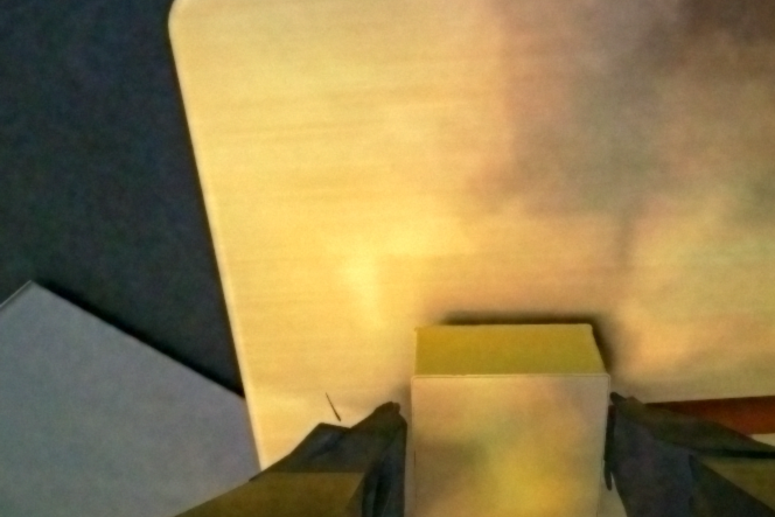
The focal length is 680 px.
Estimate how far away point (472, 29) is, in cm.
8.8
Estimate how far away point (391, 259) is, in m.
0.099
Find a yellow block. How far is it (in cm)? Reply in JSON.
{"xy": [496, 418], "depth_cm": 8.4}
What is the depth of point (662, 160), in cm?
9.4
